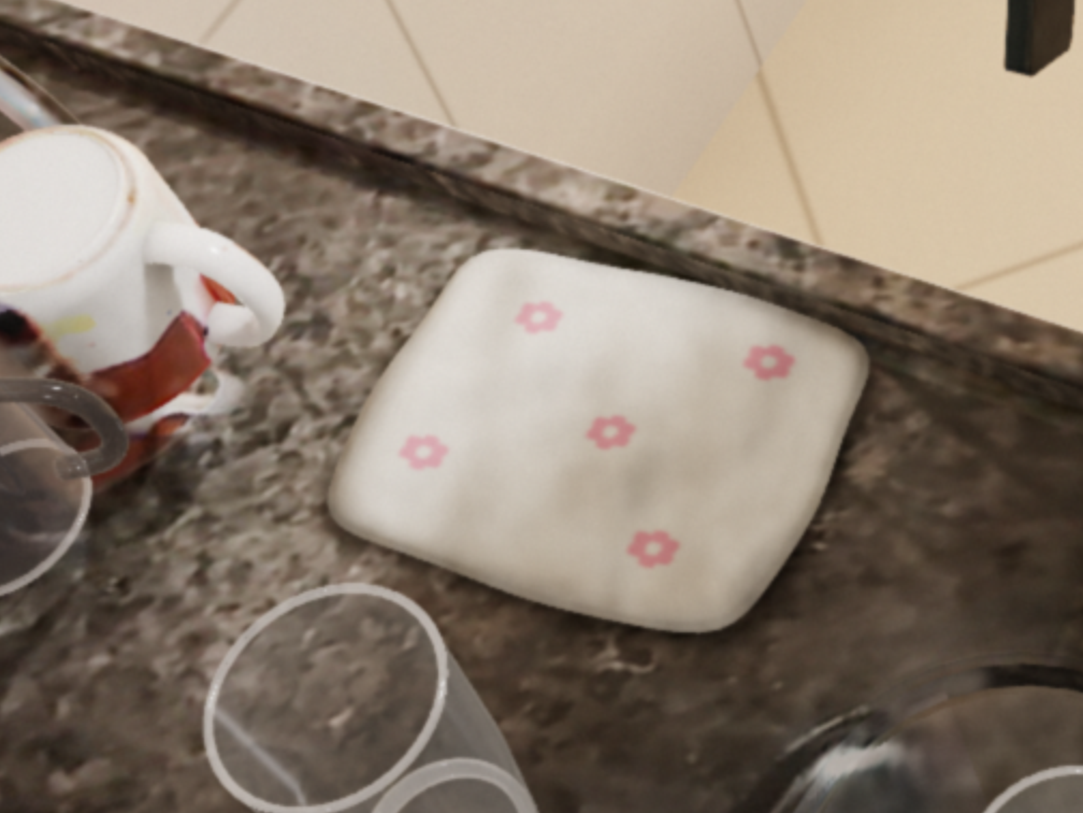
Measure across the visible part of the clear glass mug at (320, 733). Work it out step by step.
Actual span: about 9.7 cm
Opposite edges: (204, 733), (502, 733)
Span in pixels = 502 - 204 = 298 px
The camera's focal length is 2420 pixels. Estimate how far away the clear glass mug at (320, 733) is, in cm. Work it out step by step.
Depth = focal length * actual span / span in pixels = 2420 * 9.7 / 298 = 78.8 cm
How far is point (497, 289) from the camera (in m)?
1.00
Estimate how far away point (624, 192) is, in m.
1.00
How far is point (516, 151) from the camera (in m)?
1.03
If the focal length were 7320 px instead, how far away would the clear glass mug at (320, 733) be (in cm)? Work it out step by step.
Depth = focal length * actual span / span in pixels = 7320 * 9.7 / 298 = 238.3 cm
